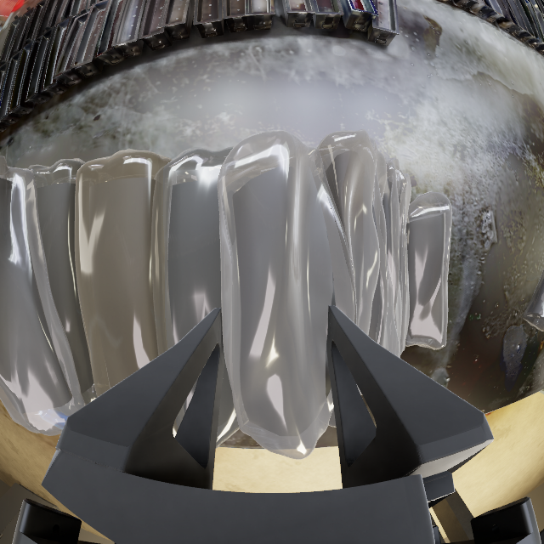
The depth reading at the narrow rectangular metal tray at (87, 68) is 20.2 centimeters.
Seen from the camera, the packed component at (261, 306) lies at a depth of 8.4 centimeters.
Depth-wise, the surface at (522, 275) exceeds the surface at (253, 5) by 6.3 centimeters.
